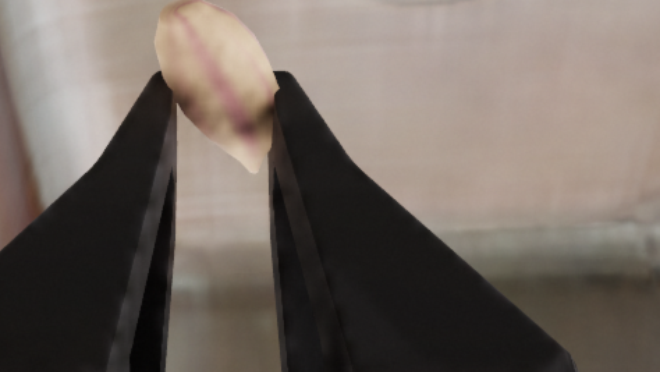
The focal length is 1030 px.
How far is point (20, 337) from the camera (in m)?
0.090
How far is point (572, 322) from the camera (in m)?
0.460
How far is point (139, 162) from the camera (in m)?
0.124
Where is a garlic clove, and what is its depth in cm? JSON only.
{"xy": [194, 50], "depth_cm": 13.9}
